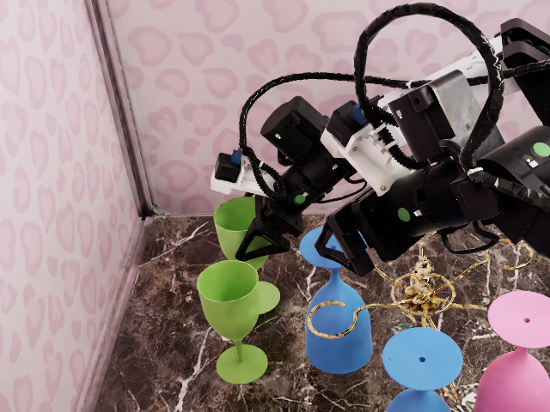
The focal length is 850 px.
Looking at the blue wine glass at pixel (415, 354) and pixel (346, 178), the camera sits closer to the blue wine glass at pixel (415, 354).
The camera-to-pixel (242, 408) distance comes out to 1.163m.
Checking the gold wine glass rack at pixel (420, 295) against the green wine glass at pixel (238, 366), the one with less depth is the gold wine glass rack.
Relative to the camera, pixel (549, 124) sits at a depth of 1.023m.
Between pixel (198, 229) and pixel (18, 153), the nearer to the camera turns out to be pixel (18, 153).
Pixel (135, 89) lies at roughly 1.444m from the camera.
